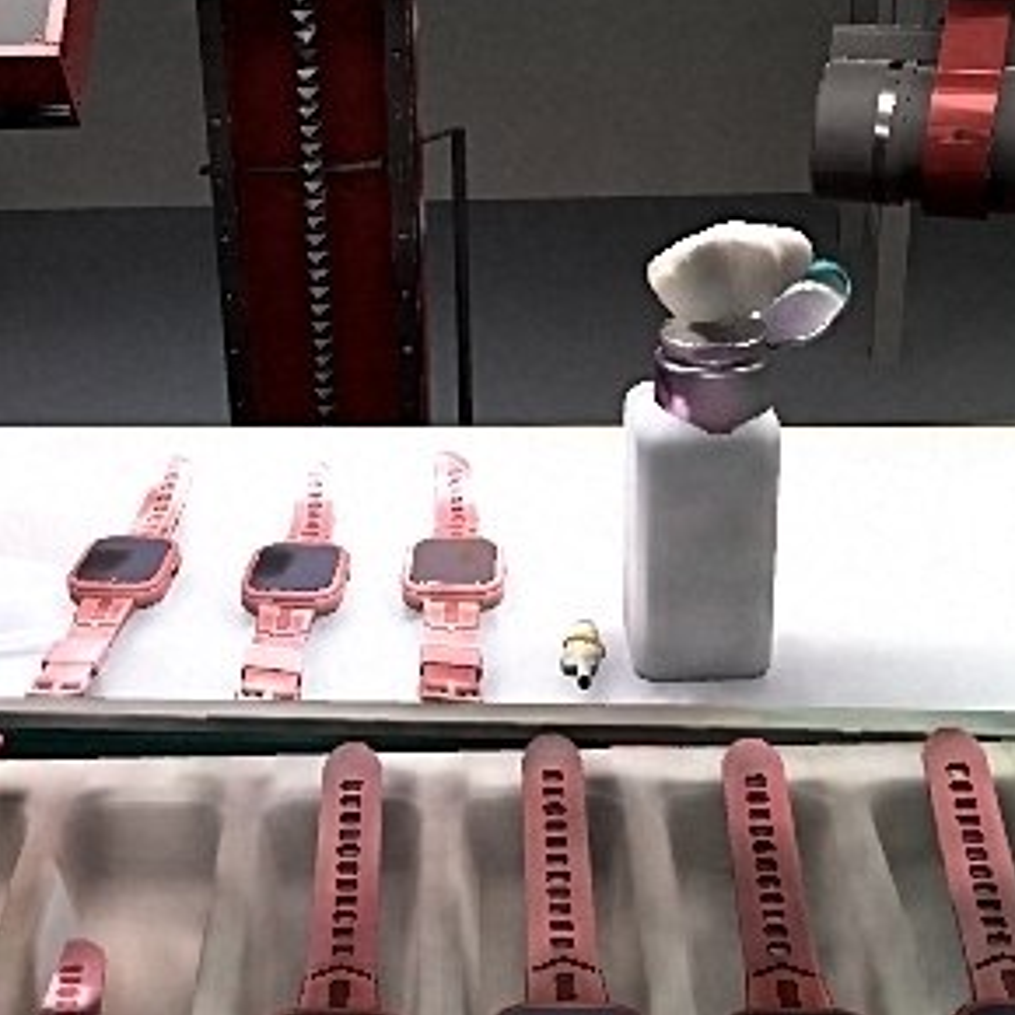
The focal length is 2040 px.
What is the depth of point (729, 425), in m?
0.753
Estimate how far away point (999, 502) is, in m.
0.929
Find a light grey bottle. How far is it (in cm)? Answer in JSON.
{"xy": [701, 418], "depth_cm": 75.3}
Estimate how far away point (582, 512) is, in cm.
94.9
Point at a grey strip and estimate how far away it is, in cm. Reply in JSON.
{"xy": [537, 715], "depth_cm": 76.3}
